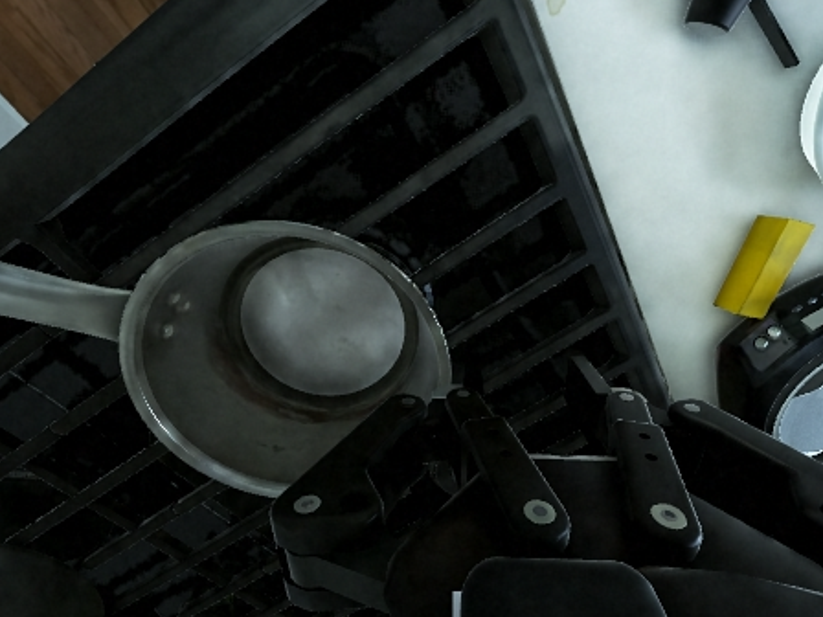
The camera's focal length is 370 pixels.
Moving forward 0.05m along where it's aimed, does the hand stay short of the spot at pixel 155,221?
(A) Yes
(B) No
A
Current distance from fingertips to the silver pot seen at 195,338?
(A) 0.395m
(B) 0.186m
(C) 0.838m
B
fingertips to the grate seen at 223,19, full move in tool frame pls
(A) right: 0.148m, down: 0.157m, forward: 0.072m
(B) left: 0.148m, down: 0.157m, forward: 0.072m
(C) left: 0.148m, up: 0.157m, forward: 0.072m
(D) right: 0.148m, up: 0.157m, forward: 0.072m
C
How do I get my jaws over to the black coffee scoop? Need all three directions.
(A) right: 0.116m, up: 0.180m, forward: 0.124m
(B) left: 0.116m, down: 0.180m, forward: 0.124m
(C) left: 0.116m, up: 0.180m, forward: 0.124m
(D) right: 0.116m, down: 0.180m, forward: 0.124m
A
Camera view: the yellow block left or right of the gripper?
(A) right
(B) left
A
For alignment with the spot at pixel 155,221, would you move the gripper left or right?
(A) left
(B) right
A
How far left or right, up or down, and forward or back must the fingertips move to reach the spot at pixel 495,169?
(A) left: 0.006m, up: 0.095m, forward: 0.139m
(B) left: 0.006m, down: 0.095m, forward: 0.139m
A
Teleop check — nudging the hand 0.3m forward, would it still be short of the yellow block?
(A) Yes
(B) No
B
